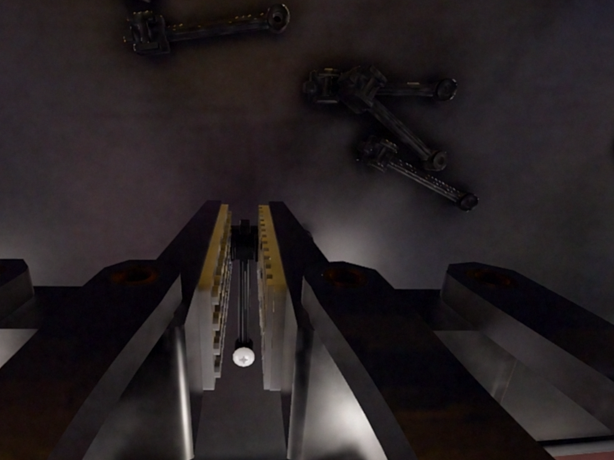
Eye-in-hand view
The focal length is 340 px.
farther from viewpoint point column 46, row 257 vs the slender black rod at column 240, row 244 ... point column 46, row 257
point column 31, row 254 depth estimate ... 12.2 cm
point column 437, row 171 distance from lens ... 13.9 cm
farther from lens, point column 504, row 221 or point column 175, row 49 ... point column 504, row 221
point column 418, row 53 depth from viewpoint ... 12.5 cm
